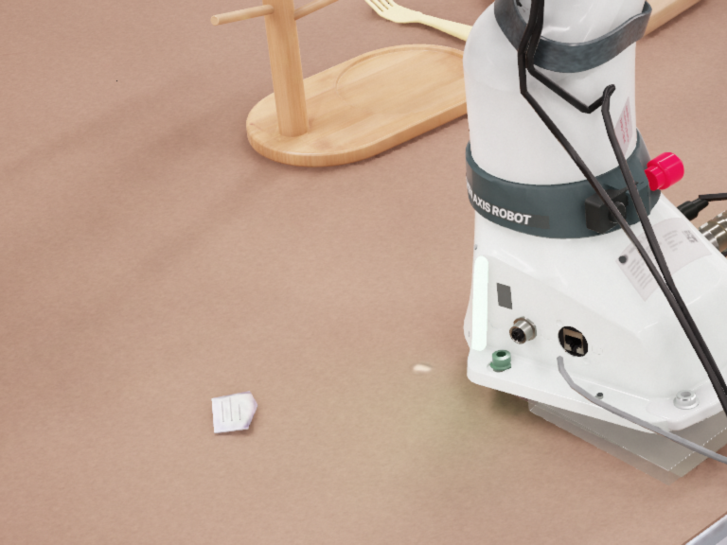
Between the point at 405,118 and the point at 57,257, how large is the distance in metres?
0.314

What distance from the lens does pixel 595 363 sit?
164.3 cm

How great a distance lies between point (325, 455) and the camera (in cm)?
167.4

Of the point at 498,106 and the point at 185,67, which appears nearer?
the point at 498,106

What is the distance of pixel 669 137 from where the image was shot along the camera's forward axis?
6.573 ft

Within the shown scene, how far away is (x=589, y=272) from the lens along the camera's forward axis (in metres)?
1.622

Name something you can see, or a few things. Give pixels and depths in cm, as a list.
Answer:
- yellow fork (396,10): 224.0 cm
- paper slip (232,414): 171.6 cm
- wooden rack (420,76): 211.1 cm

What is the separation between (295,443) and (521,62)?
1.038ft

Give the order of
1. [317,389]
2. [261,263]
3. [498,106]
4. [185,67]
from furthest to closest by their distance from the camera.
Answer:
1. [185,67]
2. [261,263]
3. [317,389]
4. [498,106]

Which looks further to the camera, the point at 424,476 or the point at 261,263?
the point at 261,263

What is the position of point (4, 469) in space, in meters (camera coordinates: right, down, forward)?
(-0.242, 0.133, 1.694)

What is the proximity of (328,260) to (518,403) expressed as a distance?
0.809 ft

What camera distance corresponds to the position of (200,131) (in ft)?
6.840

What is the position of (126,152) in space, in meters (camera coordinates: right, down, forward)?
(-0.195, -0.099, 2.066)

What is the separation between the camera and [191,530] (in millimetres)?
1617

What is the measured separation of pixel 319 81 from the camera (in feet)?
6.932

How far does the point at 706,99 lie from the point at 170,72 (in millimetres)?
469

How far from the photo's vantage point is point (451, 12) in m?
2.235
